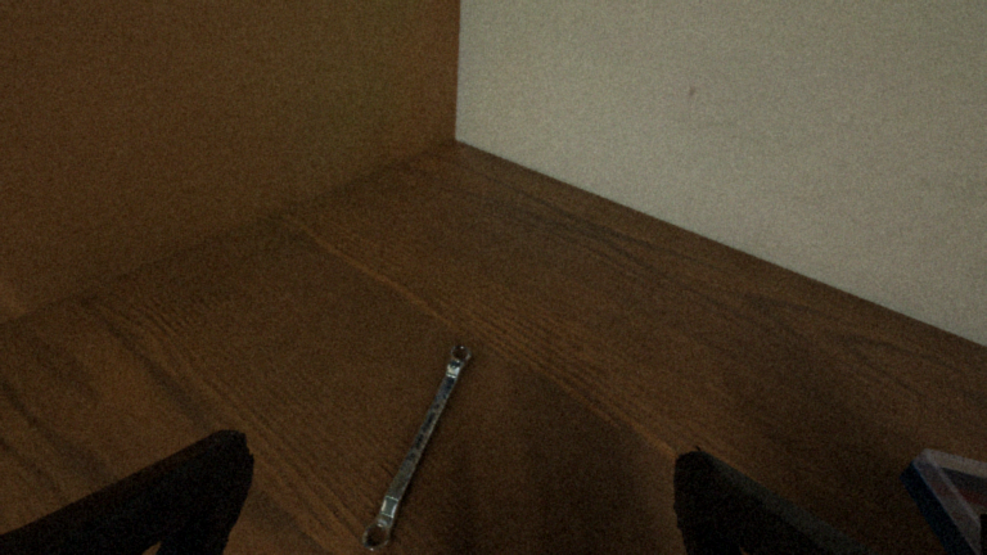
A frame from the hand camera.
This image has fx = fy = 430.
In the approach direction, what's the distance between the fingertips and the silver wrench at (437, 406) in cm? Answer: 19.7 cm
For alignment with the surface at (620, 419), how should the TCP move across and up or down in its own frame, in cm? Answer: 11.3 cm to the right, then 16.3 cm down
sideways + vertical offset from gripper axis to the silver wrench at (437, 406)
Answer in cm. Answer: 3.2 cm to the left, then 14.3 cm down
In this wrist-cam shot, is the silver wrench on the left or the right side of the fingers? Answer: left
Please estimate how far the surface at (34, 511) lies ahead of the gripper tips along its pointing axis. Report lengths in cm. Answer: 11.8 cm
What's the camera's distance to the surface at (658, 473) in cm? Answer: 31.3 cm
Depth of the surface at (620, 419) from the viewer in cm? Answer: 34.5 cm
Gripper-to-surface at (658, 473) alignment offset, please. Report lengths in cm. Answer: 13.0 cm to the right, then 17.8 cm down
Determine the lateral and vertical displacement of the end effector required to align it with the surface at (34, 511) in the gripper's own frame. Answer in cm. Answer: 26.3 cm to the left, then 15.1 cm down
